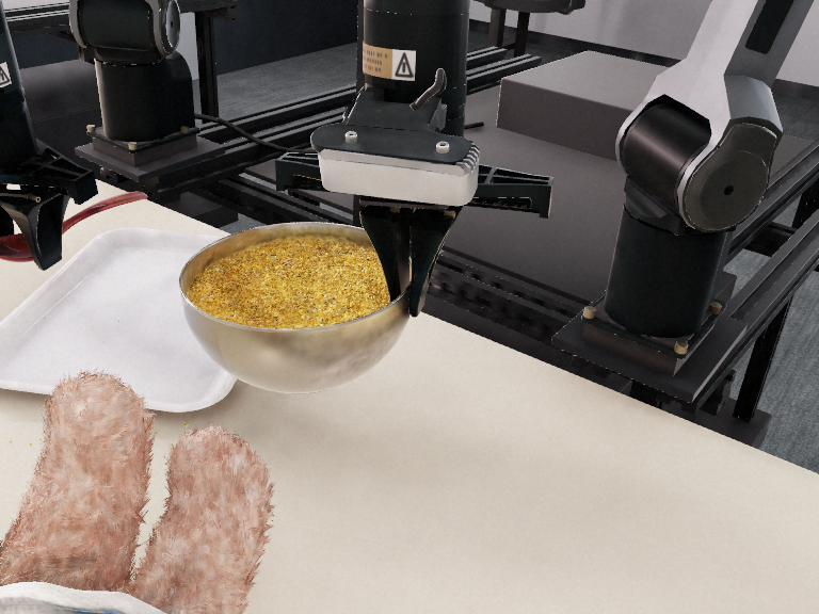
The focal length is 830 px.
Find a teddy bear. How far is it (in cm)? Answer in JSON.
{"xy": [188, 571], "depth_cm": 36.4}
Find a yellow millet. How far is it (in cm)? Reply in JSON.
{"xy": [263, 265], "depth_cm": 56.7}
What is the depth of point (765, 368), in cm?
138.0
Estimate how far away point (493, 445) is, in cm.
56.4
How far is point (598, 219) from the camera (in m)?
0.913
